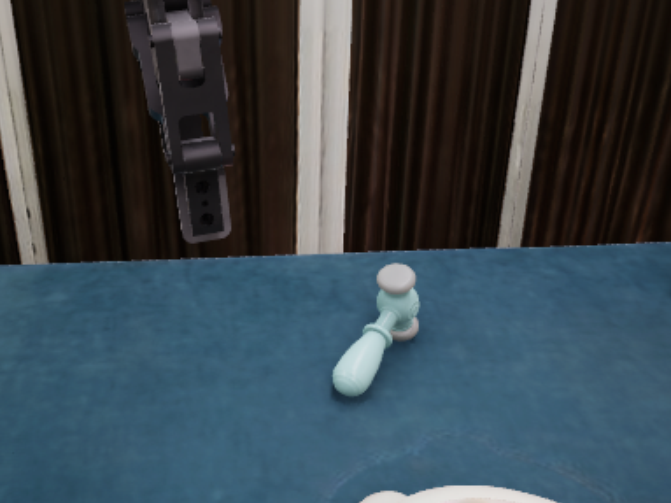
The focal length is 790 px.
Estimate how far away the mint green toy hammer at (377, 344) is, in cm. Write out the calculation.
Actual size ≈ 12.2 cm
Opposite edges: (354, 395), (412, 270)
Size in the image = √((412 − 354)² + (395 − 270)²) = 138 px
Distance from the camera = focal length × actual size ÷ size in the image = 790 × 12.2 ÷ 138 = 69.8 cm
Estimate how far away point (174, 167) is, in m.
0.310
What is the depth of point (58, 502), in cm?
56.4
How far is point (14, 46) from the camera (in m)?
1.190
